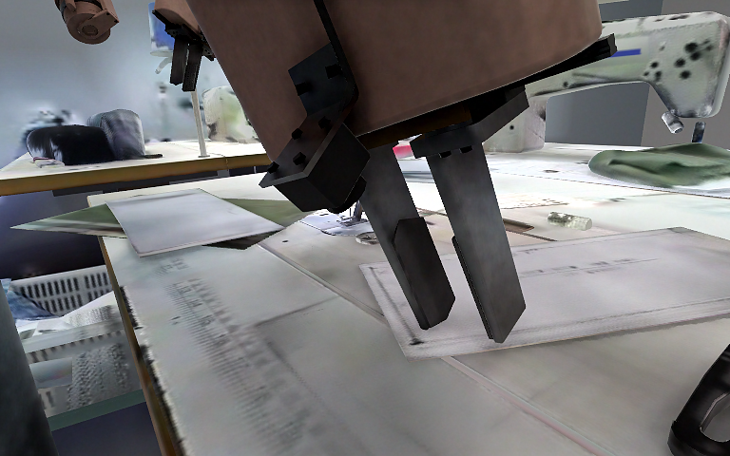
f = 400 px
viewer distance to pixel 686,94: 66.1cm
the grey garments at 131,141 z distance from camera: 115.7cm
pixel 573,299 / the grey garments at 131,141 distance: 126.4cm
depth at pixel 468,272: 15.7cm
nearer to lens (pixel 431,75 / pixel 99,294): pixel 431,75
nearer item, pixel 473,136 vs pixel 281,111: pixel 473,136
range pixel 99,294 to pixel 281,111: 97.0cm
